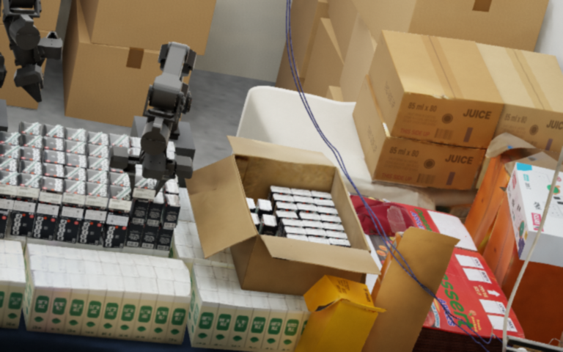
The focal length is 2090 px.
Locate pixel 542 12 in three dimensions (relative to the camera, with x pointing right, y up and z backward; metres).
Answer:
(0.749, 0.469, -5.996)

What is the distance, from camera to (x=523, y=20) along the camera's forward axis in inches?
236.01

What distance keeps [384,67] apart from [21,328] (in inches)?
57.47

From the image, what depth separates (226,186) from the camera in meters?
4.877

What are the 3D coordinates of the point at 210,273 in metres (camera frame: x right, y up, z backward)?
(-0.161, -0.223, -4.743)

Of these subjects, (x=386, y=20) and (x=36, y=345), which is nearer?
(x=36, y=345)

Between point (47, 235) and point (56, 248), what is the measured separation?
4.3 centimetres

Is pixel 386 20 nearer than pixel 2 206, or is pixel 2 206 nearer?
pixel 2 206

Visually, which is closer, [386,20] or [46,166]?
[46,166]

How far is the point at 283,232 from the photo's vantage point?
16.008 ft

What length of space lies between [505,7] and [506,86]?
488 millimetres

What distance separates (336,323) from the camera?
4608mm

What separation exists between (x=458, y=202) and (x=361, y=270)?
103.5cm

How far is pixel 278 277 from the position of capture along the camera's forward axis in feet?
15.478

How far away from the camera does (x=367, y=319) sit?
15.156 feet

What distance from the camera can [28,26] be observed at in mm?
4635

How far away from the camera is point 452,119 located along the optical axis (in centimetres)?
542.4
